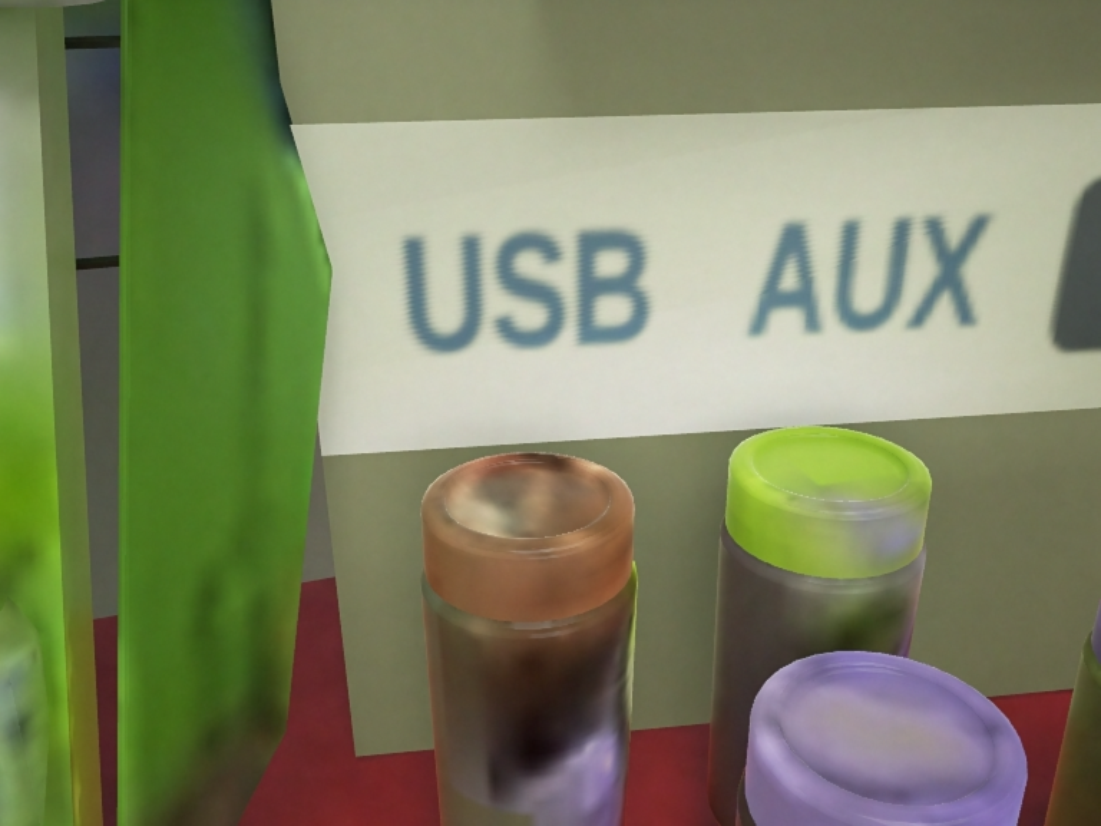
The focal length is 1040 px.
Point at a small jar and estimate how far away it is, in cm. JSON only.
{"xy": [509, 585], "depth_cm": 17.9}
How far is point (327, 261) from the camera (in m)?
0.206
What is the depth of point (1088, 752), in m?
0.201
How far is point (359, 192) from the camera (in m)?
0.202
